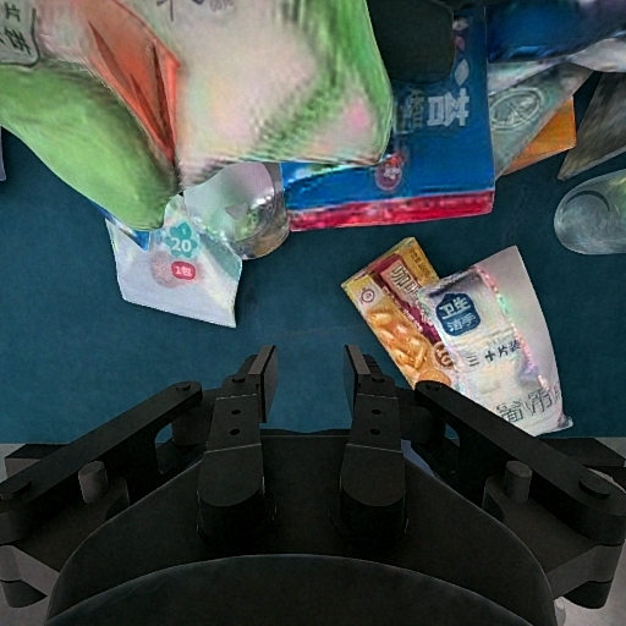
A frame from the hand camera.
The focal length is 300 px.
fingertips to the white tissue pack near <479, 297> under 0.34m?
yes
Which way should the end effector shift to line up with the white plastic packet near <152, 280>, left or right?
left
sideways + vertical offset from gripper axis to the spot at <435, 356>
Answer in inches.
right 4.5in; down 1.7in
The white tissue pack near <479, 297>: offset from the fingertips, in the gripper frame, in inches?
right 5.2in; up 0.7in; forward 3.7in
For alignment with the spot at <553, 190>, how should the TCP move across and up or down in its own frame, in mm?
right 221mm; up 106mm
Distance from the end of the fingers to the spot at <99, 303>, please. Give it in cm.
~25.8cm
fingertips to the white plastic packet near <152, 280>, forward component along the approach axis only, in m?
~0.125m
